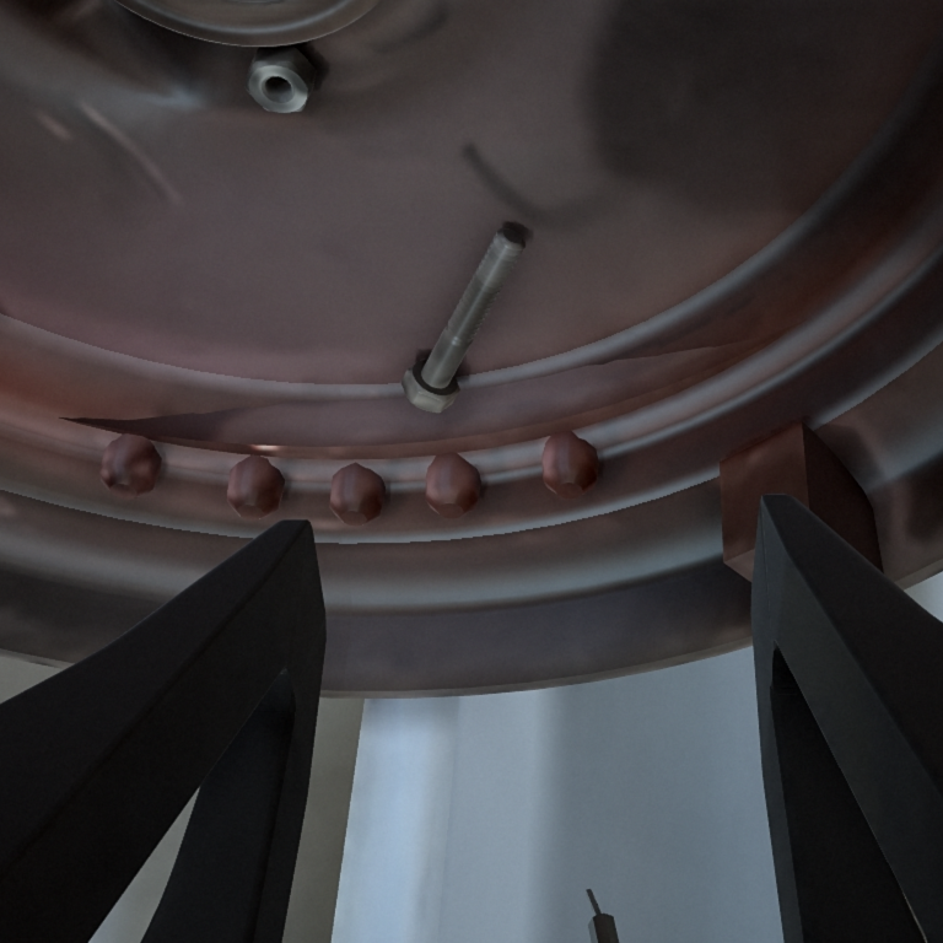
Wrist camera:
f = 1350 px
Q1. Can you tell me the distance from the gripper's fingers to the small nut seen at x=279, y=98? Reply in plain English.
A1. From the fingertips, the distance to the small nut seen at x=279, y=98 comes to 7.2 cm.

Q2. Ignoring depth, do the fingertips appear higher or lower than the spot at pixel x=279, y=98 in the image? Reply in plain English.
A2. The fingertips are lower in the image.

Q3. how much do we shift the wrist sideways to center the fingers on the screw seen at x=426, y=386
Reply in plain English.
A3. To be in line with the screw seen at x=426, y=386, the fingertips should slide 1.9 cm to the left.

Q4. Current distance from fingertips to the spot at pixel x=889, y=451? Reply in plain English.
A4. Right now, the spot at pixel x=889, y=451 is 7.4 cm from the gripper tips.

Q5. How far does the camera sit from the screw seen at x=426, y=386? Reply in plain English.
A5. The camera is separated from the screw seen at x=426, y=386 by 19.7 cm.

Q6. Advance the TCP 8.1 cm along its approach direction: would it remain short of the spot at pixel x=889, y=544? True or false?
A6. false

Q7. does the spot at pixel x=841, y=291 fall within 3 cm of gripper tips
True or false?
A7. false

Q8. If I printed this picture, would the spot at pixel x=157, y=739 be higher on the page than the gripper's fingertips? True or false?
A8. False.

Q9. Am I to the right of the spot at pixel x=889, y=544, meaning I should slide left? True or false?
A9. false

